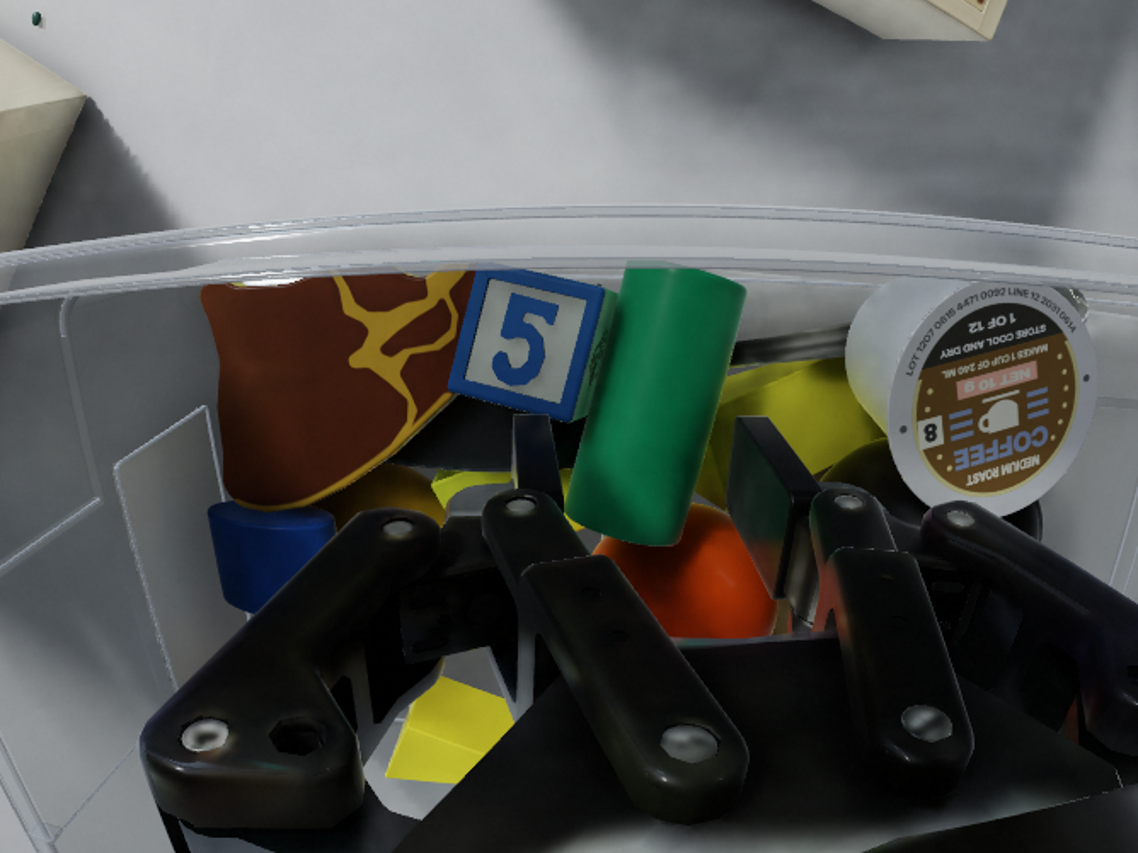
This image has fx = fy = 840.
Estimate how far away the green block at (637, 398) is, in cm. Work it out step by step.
True span ≈ 2.8 cm
Opposite edges: (594, 387), (715, 419)
Apparent span = sqrt((715 - 594)^2 + (419 - 387)^2) = 125 px
Depth = focal length * true span / apparent span = 840 * 2.8 / 125 = 18.8 cm
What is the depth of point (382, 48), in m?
0.20
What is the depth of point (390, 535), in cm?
11.7
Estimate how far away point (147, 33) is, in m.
0.20
